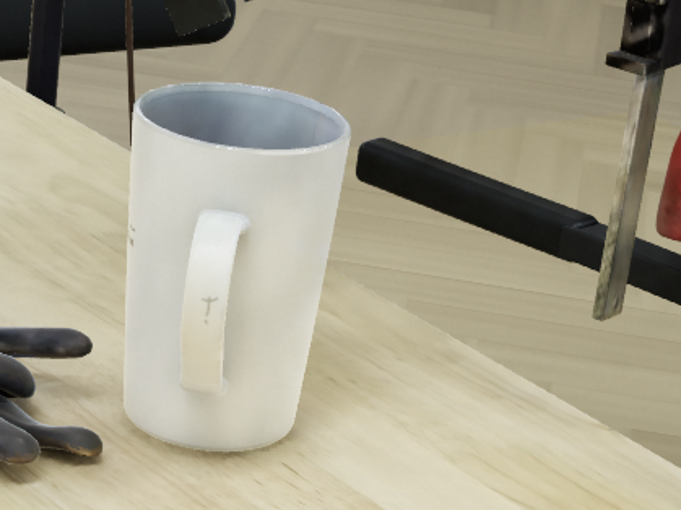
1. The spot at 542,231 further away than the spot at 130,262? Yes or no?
yes
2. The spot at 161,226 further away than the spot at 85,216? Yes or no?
no
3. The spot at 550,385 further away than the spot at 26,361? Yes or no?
yes
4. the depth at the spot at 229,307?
roughly 38 inches
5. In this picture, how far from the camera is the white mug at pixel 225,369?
roughly 38 inches
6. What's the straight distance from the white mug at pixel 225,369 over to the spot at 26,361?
roughly 5 inches
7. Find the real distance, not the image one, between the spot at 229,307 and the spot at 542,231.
roughly 16 inches
